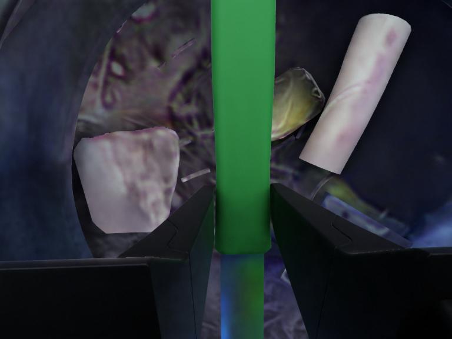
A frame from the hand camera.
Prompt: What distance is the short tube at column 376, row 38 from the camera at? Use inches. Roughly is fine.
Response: That's 8 inches.

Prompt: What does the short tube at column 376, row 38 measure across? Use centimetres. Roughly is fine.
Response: About 4 centimetres across.

